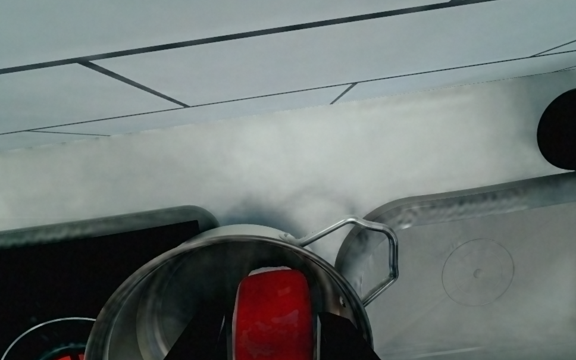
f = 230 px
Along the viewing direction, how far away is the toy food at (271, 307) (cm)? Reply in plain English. Roughly 7.9 centimeters from the viewpoint.
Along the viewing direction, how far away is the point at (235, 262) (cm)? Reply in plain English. Roughly 10.5 centimeters from the viewpoint.
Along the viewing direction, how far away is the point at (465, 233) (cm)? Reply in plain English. Roughly 18.2 centimeters from the viewpoint.
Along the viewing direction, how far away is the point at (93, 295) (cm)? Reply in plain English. Roughly 10.7 centimeters from the viewpoint.
